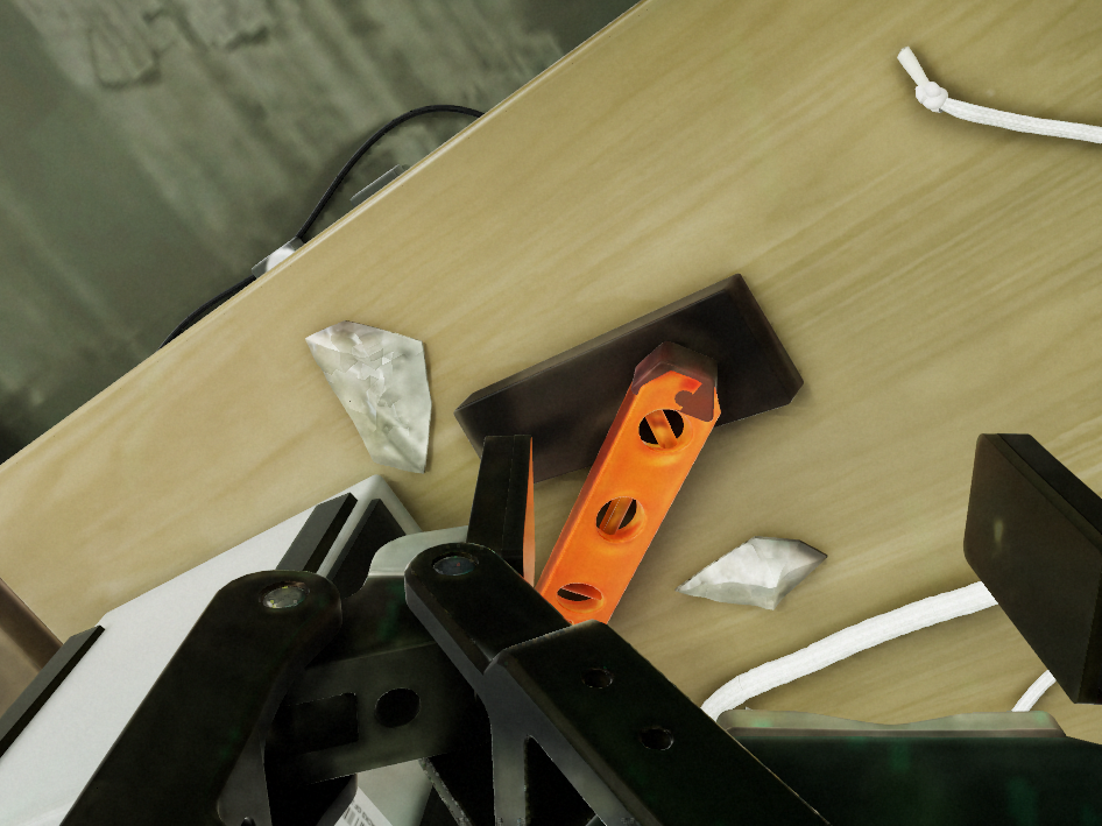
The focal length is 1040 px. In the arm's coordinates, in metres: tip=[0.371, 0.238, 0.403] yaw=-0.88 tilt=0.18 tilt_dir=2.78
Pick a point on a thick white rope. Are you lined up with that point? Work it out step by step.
Thick white rope: pixel (838, 648)
Going straight down, the gripper lands at: (735, 102)
Offset right in the image ≈ 0.069 m
Offset up in the image ≈ -0.275 m
Image right, in the arm's axes = (cos(yaw), sin(yaw)) = (cos(-0.88), sin(-0.88)) = (0.637, -0.771)
Image up, in the arm's axes = (-sin(yaw), cos(yaw)) = (0.771, 0.637)
Move = offset right · image right + offset up · image up = 0.069 · (0.637, -0.771) + (-0.275) · (0.771, 0.637) = (-0.168, -0.228) m
New position = tip + move = (0.371, 0.238) + (-0.168, -0.228) = (0.203, 0.010) m
Length of the move = √((-0.168)² + (-0.228)²) = 0.283 m
Lined up (within 0.02 m)? 0.283 ≥ 0.02, so no
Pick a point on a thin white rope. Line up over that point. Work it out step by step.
Thin white rope: pixel (939, 96)
Going straight down, the gripper lands at: (735, 102)
Offset right in the image ≈ 0.079 m
Offset up in the image ≈ 0.006 m
Image right, in the arm's axes = (cos(yaw), sin(yaw)) = (cos(-0.88), sin(-0.88)) = (0.637, -0.771)
Image up, in the arm's axes = (-sin(yaw), cos(yaw)) = (0.771, 0.637)
Move = offset right · image right + offset up · image up = 0.079 · (0.637, -0.771) + 0.006 · (0.771, 0.637) = (0.055, -0.057) m
New position = tip + move = (0.371, 0.238) + (0.055, -0.057) = (0.426, 0.181) m
Length of the move = √(0.055² + (-0.057)²) = 0.079 m
Lined up already (within 0.02 m)? 0.079 ≥ 0.02, so no
